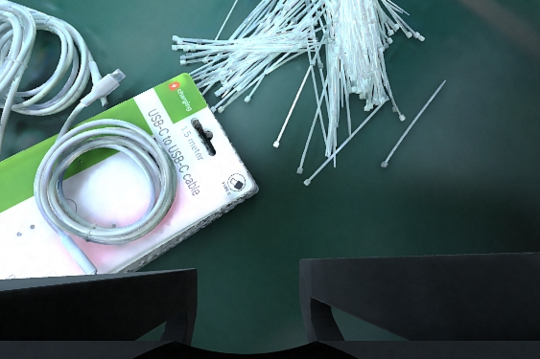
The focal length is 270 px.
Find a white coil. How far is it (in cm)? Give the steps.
Location: (70, 150)
Opposite edges: (64, 123), (150, 231)
Size in the image = √((150 − 64)² + (231 − 123)²) = 138 px
Physical size ≈ 9.4 cm
Distance from the camera = focal length × physical size ÷ size in the image = 270 × 9.4 ÷ 138 = 18.4 cm
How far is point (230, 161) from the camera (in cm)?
19.3
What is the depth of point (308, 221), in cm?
21.6
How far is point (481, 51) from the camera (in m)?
0.26
